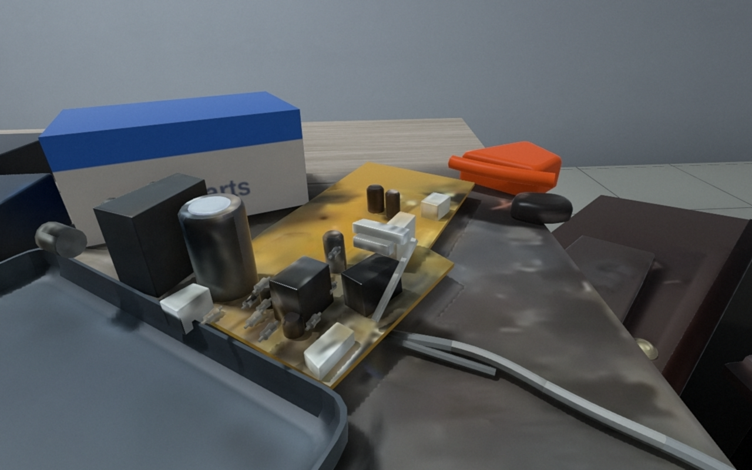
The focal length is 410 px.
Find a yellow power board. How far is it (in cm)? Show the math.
Pixel: (298, 268)
Opposite edges: (99, 227), (429, 291)
Span in pixels = √((429 - 99)² + (291 - 227)²) = 336 px
Actual span ≈ 9.6 cm
Distance = focal length × actual span / span in pixels = 410 × 9.6 / 336 = 11.7 cm
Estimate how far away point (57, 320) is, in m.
0.125
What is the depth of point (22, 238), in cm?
15.6
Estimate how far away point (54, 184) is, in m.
0.174
